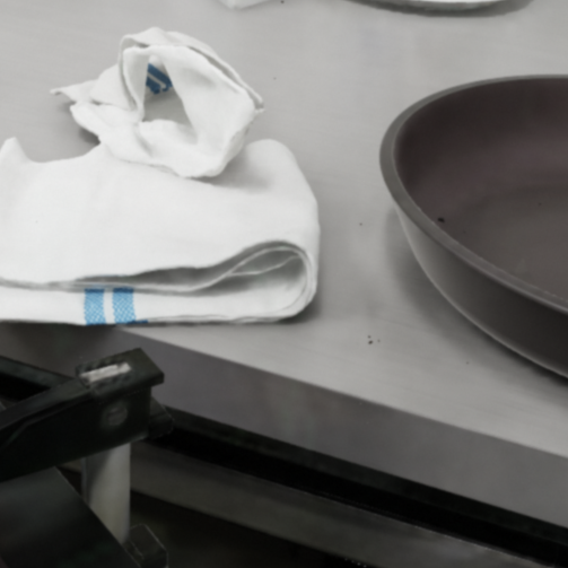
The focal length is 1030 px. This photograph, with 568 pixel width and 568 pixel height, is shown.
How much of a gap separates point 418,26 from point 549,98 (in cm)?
28.0

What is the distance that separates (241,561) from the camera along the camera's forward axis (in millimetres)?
610

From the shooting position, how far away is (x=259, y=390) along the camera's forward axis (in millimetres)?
485

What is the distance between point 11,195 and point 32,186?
15mm

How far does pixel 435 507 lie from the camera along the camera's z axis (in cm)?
56.5

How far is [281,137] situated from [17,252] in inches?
9.45

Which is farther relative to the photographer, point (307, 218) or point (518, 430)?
point (307, 218)

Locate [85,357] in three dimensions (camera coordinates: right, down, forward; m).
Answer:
(-0.099, 0.037, 0.514)

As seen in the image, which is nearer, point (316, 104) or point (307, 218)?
point (307, 218)

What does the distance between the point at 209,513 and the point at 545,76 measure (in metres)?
0.347

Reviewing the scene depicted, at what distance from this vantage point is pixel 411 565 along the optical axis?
0.567 metres

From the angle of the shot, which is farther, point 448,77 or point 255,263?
point 448,77

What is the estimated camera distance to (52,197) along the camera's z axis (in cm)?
56.5

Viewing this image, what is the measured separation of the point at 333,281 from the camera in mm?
548

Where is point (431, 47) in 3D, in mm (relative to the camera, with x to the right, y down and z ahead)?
(125, -200, 876)

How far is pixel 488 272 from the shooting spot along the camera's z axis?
452 millimetres

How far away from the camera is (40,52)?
0.797 m
